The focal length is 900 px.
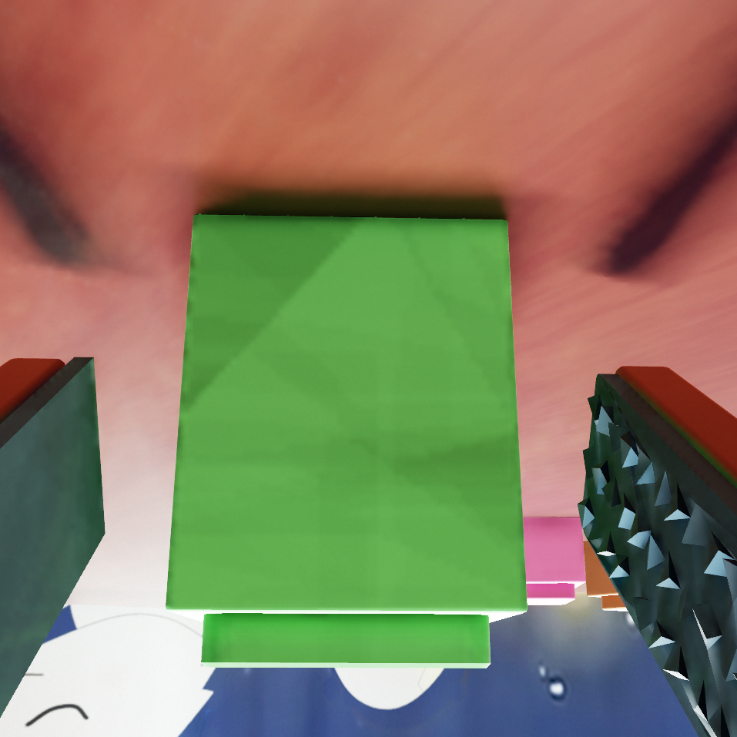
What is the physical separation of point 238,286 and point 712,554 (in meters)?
0.05

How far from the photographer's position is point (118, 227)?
9.3cm

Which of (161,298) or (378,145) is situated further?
(161,298)

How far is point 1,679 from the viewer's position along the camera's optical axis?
69mm

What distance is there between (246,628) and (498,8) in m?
0.06

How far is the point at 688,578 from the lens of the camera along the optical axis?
69 millimetres

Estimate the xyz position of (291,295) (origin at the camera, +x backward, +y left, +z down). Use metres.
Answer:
(-0.087, 0.007, -0.007)

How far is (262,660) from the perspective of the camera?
0.08 meters

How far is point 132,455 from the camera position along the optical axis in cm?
19.3

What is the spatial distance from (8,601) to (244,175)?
4.2 cm

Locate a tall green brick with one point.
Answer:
(402, 378)

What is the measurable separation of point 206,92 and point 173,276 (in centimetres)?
3.7

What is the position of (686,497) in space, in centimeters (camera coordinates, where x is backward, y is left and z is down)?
(-6.9, -2.4, 1.0)

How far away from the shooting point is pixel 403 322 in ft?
0.28

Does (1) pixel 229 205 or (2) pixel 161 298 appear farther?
(2) pixel 161 298

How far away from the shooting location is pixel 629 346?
0.13 meters

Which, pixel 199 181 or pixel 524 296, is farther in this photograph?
pixel 524 296

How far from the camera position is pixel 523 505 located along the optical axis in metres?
0.25
